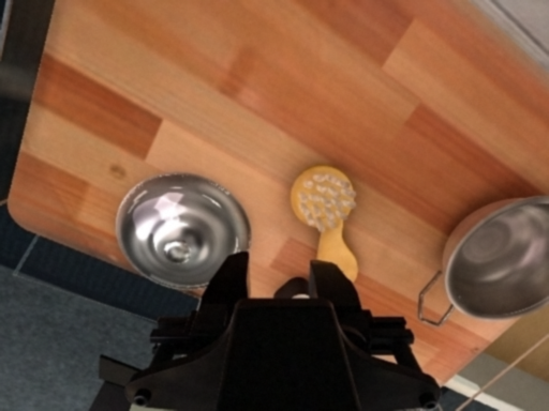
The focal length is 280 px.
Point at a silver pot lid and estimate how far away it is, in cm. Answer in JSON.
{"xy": [203, 217], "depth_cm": 18.0}
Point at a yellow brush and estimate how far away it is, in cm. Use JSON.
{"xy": [316, 204], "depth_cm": 17.7}
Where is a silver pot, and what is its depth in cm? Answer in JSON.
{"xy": [514, 285], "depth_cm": 21.1}
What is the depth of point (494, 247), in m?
0.211
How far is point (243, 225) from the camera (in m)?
0.191
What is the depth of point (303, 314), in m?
0.076
